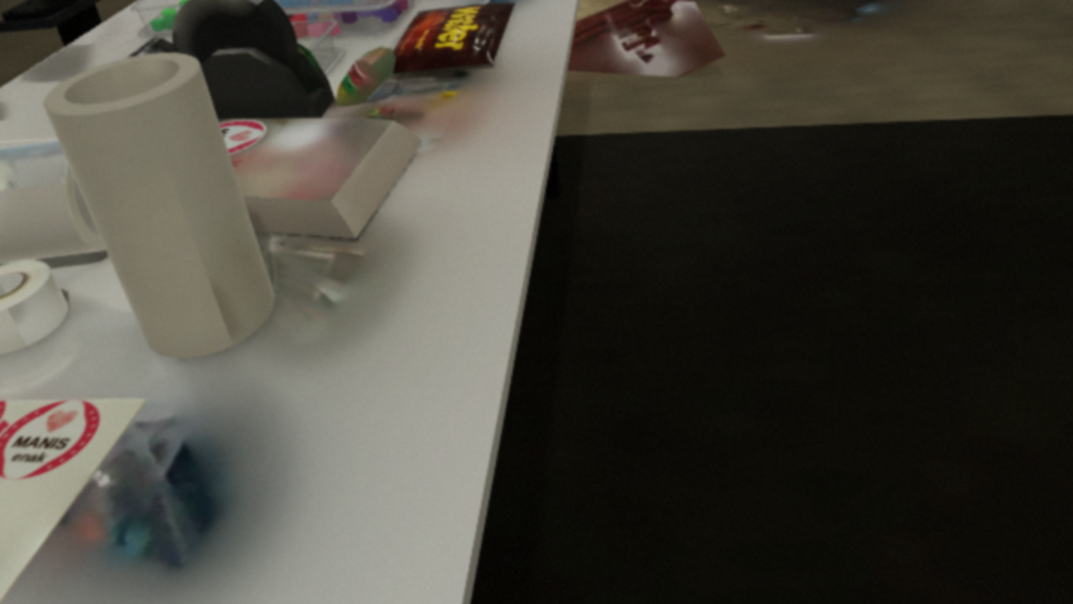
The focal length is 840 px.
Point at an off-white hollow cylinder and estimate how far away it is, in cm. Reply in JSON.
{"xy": [137, 186], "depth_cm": 41.1}
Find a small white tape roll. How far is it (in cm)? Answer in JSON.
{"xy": [36, 300], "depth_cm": 49.2}
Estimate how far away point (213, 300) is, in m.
0.452
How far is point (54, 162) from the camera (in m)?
0.538
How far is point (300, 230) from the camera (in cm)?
55.8
